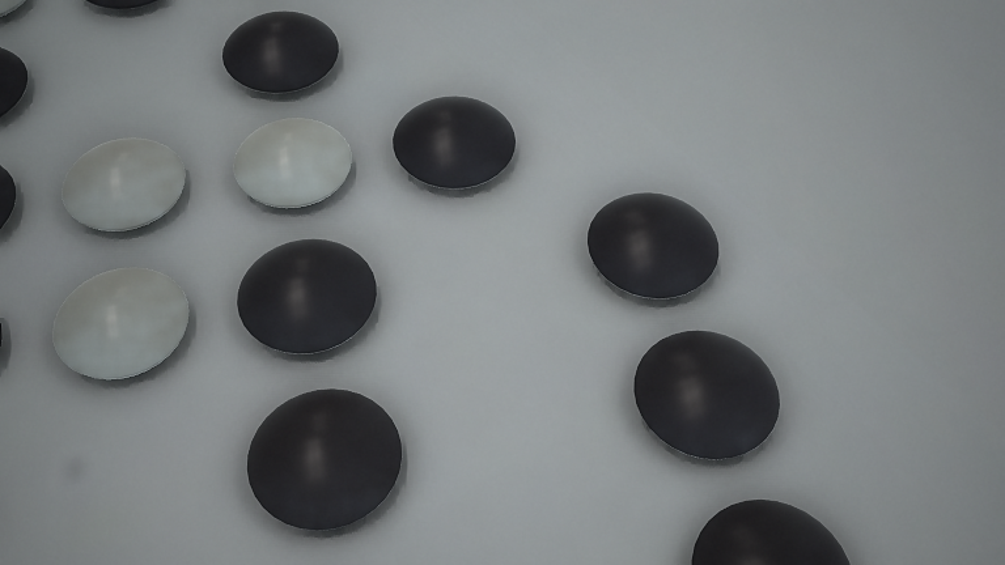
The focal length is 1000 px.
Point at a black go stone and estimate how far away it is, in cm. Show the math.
Position in the image: (346, 466)
Endpoints: (247, 467), (401, 452)
Size in pixels = √((401 - 247)² + (467 - 452)²) = 155 px
Actual size ≈ 1.8 cm
Depth = focal length · actual size / size in pixels = 1000 · 1.8 / 155 = 11.6 cm
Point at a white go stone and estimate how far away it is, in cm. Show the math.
Position in the image: (136, 168)
Endpoints: (61, 196), (184, 172)
Size in pixels = √((184 - 61)² + (196 - 172)²) = 125 px
Actual size ≈ 1.7 cm
Depth = focal length · actual size / size in pixels = 1000 · 1.7 / 125 = 13.6 cm
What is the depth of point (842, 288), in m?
0.14
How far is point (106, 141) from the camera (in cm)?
15.0
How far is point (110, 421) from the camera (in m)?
0.12
